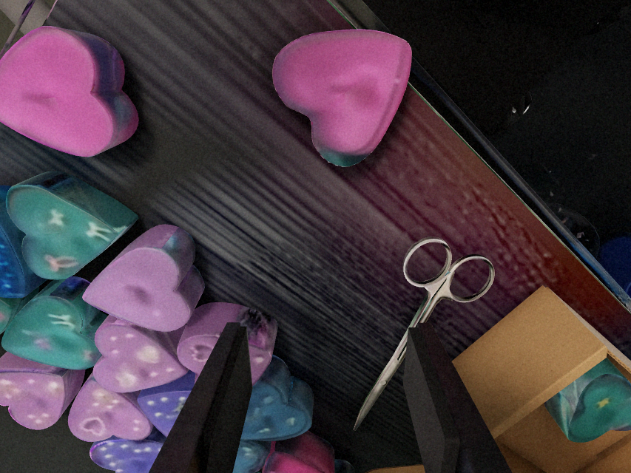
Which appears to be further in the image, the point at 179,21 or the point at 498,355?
the point at 498,355

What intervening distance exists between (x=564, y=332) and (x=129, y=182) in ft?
0.64

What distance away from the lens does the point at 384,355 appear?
0.20 m

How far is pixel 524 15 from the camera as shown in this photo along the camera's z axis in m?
0.88

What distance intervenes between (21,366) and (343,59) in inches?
7.62

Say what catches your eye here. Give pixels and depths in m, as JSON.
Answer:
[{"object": "lilac heart candle", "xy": [163, 261], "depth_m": 0.153}, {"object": "pink heart candle", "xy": [61, 107], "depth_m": 0.132}, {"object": "teal heart candle", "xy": [67, 230], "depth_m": 0.154}]

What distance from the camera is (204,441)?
0.08 m

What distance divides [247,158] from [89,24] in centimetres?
7.1

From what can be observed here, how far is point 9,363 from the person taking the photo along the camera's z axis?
0.18 metres

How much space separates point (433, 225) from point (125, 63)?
0.14 m

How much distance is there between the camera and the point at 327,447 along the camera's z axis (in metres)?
0.22

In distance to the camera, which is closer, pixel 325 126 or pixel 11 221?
pixel 325 126

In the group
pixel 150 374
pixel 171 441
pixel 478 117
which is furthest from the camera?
pixel 478 117

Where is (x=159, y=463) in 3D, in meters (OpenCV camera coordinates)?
(-0.030, 0.044, 0.077)

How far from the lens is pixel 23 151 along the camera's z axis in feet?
0.53

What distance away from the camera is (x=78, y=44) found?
124 millimetres

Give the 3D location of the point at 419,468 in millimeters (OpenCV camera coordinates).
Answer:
(45, 101, 168)

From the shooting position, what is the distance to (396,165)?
6.42 inches
